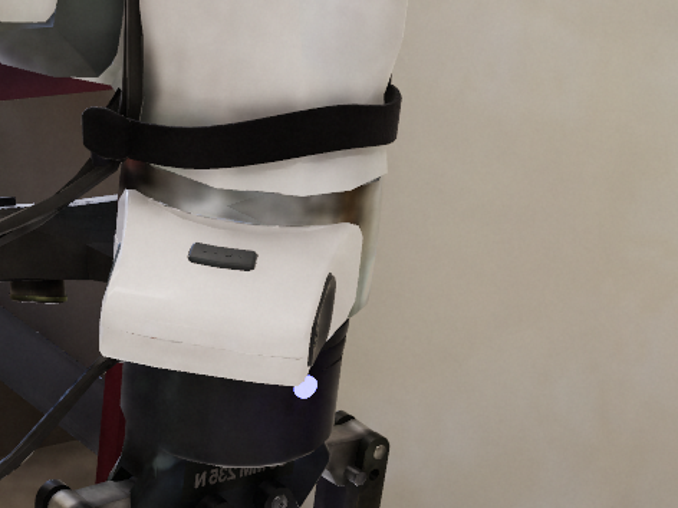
**Report the depth value at point [142, 2].
(1) 336 millimeters
(2) 655 millimeters**
(2)

**Compute the norm of the vector from point [529, 55] to point [142, 2].
(1) 2331 millimeters
(2) 3751 millimeters
(3) 1449 millimeters**
(3)

**Let me know the depth of point [388, 290].
(1) 2297 millimeters
(2) 11934 millimeters
(3) 3978 millimeters
(4) 6890 millimeters**
(1)

**Point [388, 290] is how far from point [637, 403]?
(1) 672 millimeters
(2) 117 millimeters
(3) 209 millimeters
(4) 375 millimeters**
(4)

**Depth estimate for point [36, 248], please.
(1) 720 millimeters
(2) 1368 millimeters**
(1)

